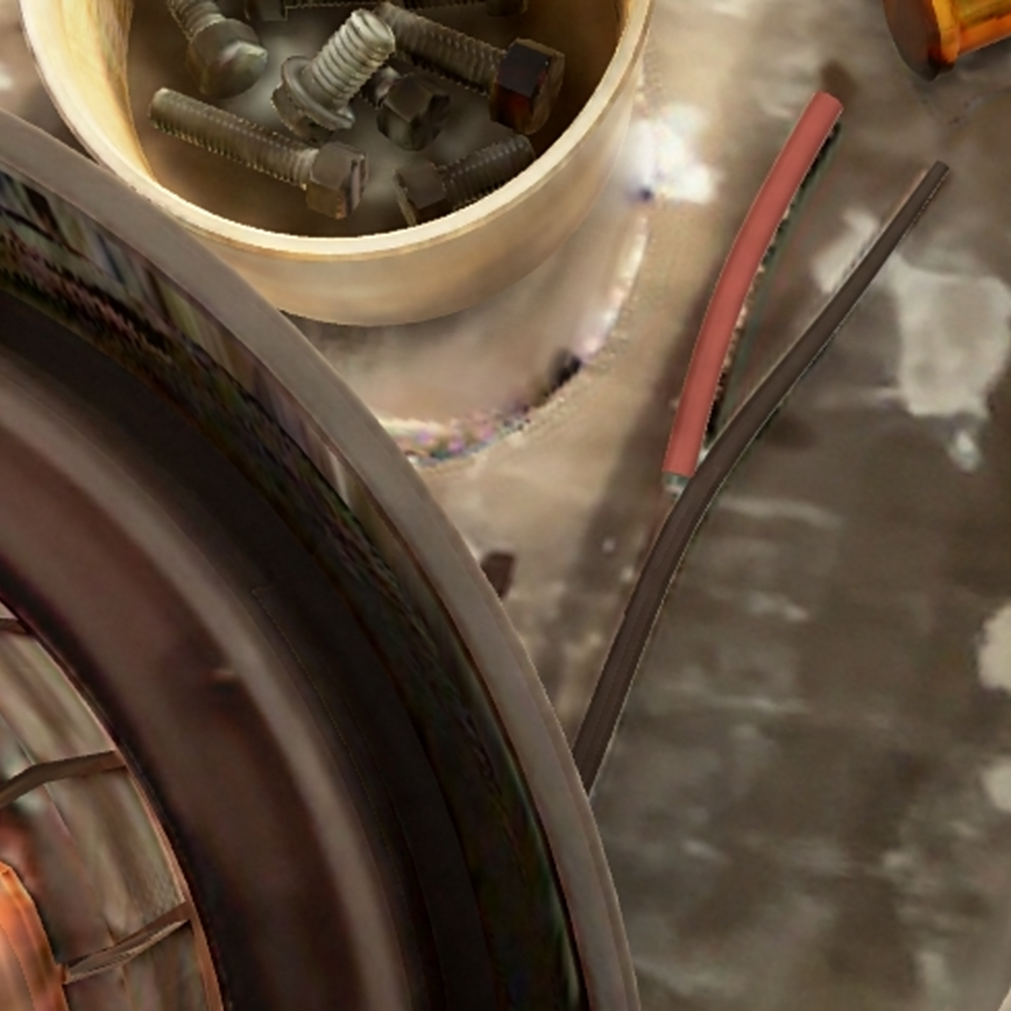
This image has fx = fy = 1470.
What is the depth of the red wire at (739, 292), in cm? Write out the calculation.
Real span ≈ 4.5 cm
Edges: (667, 473), (821, 91)
Span in pixels = √((821 − 667)² + (473 − 91)²) = 412 px
Distance = focal length × real span ÷ span in pixels = 1470 × 4.5 ÷ 412 = 16.1 cm
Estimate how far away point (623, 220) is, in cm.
16.6
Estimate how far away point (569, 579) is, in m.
0.16
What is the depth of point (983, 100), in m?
0.17
